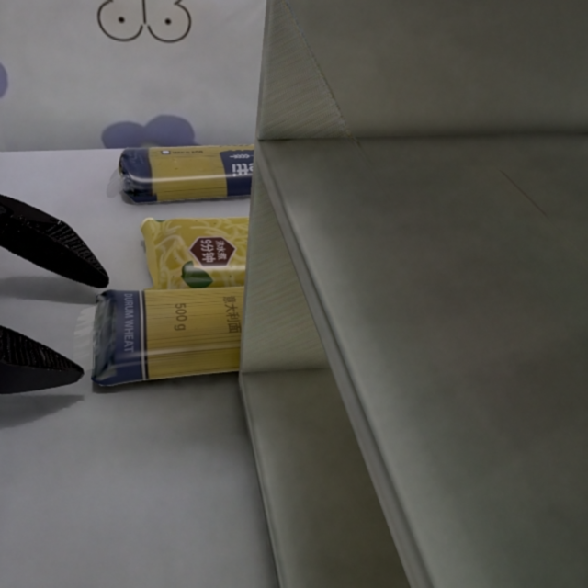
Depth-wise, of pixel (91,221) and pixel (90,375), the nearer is pixel (90,375).
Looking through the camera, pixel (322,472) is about 36.3 cm away.
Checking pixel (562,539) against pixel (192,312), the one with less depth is pixel (562,539).
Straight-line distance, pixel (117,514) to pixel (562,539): 25.9 cm.
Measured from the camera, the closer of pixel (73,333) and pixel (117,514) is pixel (117,514).
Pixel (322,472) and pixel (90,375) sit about 17.1 cm from each other.
